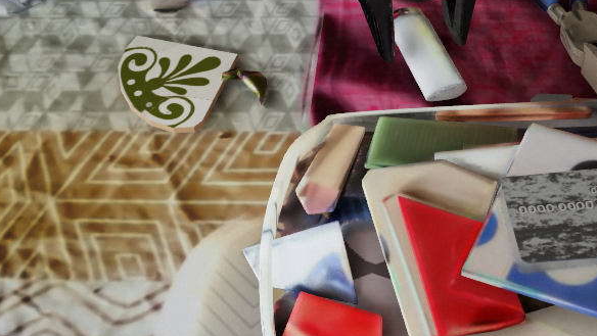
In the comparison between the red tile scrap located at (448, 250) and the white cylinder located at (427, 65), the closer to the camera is the red tile scrap.
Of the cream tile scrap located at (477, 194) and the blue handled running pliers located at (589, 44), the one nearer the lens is the cream tile scrap.
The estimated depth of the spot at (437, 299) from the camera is 48.4 cm.
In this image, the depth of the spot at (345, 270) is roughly 52.3 cm.
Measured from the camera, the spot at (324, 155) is 56.0 cm away.
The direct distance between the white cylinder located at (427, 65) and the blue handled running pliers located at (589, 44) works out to 9.3 cm.
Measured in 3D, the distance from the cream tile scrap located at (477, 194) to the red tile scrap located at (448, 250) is 3.9 cm.
